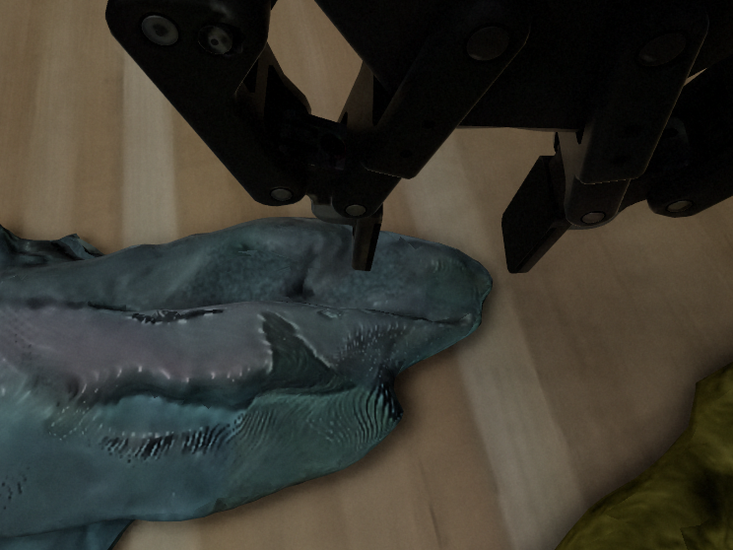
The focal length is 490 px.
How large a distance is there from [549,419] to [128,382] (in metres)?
0.153

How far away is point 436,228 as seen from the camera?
0.207 m

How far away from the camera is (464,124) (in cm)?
9.7

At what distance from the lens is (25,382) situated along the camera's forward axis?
18.4cm

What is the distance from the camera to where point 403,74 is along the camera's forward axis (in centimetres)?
8.5

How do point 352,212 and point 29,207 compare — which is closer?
point 352,212

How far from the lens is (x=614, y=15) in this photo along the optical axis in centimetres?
7.4

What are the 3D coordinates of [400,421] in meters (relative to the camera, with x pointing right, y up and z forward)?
(0.012, -0.053, 0.178)

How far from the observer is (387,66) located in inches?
3.29

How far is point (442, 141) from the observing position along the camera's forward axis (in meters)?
0.090

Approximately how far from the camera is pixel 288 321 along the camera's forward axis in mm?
185

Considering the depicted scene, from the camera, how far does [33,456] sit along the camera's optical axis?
17.3 cm

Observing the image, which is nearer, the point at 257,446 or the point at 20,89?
the point at 257,446

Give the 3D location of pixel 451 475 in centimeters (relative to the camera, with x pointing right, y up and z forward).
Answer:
(2.9, -6.9, 16.9)

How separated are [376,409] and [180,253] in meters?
0.107

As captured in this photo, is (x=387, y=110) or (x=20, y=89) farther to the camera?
(x=20, y=89)

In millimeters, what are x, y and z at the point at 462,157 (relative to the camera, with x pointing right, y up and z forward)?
(42, 52, 219)

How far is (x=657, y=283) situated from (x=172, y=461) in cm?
18.8

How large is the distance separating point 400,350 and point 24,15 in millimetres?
321

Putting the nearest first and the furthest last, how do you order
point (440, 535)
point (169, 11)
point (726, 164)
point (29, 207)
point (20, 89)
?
point (169, 11), point (726, 164), point (440, 535), point (29, 207), point (20, 89)

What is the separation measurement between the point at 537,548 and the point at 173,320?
0.496ft

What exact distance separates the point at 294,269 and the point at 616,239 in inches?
5.04

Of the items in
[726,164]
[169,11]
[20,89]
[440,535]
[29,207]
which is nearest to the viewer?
[169,11]
